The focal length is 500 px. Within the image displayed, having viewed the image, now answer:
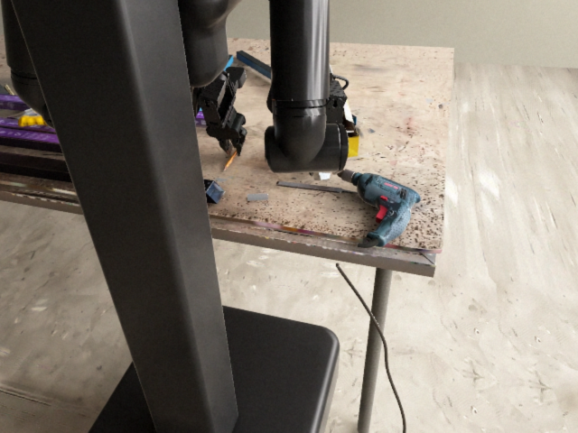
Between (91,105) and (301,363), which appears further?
(301,363)

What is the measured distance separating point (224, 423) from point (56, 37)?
93.5 centimetres

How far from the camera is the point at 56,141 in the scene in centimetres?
134.2

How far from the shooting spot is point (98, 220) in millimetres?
794

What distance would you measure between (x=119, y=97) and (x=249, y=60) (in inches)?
47.94

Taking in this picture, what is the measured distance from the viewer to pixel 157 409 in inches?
44.32

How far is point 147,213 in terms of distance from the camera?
753 millimetres

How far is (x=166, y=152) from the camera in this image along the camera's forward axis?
0.72 meters

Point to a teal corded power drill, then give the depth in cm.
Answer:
[379, 194], 108.4 cm

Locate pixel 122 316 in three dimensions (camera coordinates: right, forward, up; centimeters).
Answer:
(-31.4, 93.9, -18.8)

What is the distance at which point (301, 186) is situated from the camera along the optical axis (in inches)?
46.74

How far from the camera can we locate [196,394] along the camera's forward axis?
3.398ft

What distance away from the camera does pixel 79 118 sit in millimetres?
679

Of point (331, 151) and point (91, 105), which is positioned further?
point (331, 151)

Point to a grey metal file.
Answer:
(304, 187)

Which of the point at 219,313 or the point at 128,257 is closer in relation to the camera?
the point at 128,257

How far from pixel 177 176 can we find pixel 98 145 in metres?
0.12

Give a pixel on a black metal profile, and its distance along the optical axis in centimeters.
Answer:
[4, 166], 125.5 centimeters

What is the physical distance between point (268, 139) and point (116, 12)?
0.940 feet

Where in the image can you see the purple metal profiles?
[53, 145]

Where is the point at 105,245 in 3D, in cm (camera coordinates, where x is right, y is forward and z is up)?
(-30.6, 82.8, -4.9)
